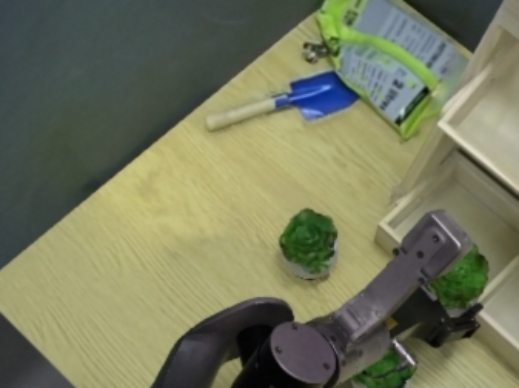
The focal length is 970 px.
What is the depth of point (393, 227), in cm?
109.8
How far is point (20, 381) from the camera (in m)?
1.812
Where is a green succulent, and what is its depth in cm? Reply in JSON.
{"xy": [318, 247], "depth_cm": 104.5}
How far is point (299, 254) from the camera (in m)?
1.046
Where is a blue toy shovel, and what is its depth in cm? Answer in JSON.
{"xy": [328, 100], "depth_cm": 119.7}
